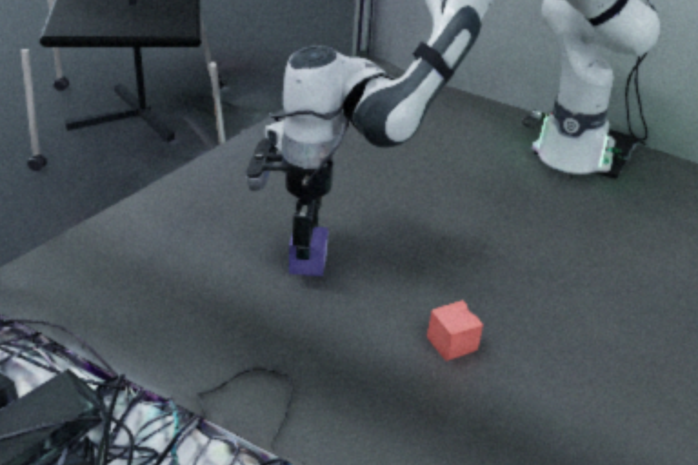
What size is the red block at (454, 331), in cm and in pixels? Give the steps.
True size ~ 8.3 cm
Edge pixels: (446, 305), (463, 355)
Size in the image = sqrt((463 - 446)**2 + (355 - 305)**2) = 53 px
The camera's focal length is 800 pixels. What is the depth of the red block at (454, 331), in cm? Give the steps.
Distance from the camera = focal length * true size / size in the image = 800 * 8.3 / 53 = 125.3 cm
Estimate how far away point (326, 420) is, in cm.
112.4
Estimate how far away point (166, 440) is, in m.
1.074
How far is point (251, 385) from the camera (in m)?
1.161
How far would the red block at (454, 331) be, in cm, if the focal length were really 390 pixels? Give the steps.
Distance from the camera = focal length * true size / size in the image = 390 * 8.3 / 53 = 61.1 cm
